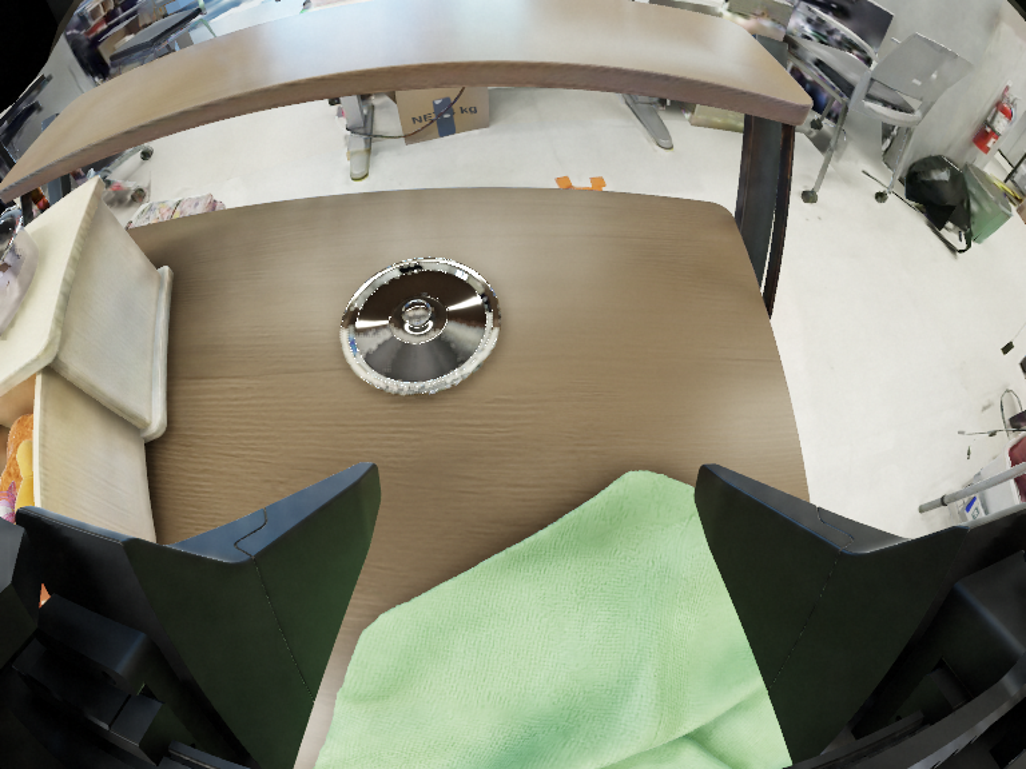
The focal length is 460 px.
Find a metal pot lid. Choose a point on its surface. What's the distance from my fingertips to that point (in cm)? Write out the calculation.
Where the fingertips would meet: pixel (541, 487), depth ≈ 10.8 cm
Metal pot lid: pixel (417, 337), depth ≈ 26.0 cm
Ahead = object depth - fingertip depth = 26.0 - 10.8 = 15.2 cm
Right of the fingertips ≈ -6.2 cm
Down from the fingertips ≈ -5.2 cm
Total distance = sqrt(ahead^2 + right^2 + down^2) = sqrt(15.2^2 + (-6.2)^2 + (-5.2)^2) = 17.2 cm
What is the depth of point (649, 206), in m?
0.319
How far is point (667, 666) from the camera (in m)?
0.170
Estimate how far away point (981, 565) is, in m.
0.035
